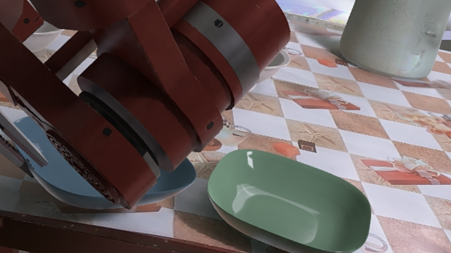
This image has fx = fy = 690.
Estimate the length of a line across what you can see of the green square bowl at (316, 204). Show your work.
Physical span ≈ 14.6 cm
Edge pixels: (210, 175), (368, 234)
Apparent span = √((368 - 210)² + (234 - 175)²) = 169 px
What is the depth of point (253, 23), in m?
0.33
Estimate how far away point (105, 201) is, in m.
0.53
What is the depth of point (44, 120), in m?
0.33
